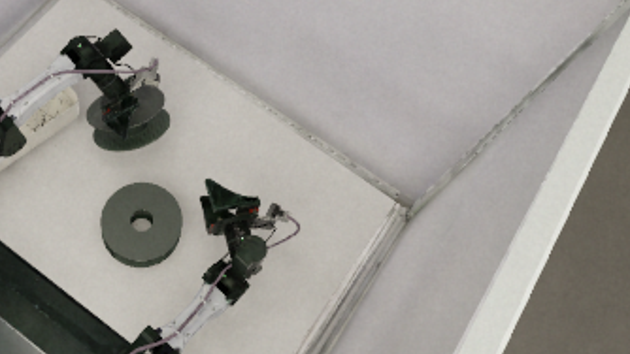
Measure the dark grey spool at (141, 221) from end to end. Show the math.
Physical size ≈ 20.9 cm
Edges: (141, 182), (141, 267)
Size in pixels = 267 - 182 = 85 px
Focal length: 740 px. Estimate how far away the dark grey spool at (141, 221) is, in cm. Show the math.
Distance from the camera = focal length · physical size / size in pixels = 740 · 20.9 / 85 = 182.0 cm
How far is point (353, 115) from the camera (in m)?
1.89
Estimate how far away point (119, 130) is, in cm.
174.3
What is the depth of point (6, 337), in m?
1.71
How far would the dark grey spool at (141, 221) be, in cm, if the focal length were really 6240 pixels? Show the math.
Distance from the camera = focal length · physical size / size in pixels = 6240 · 20.9 / 85 = 1534.3 cm
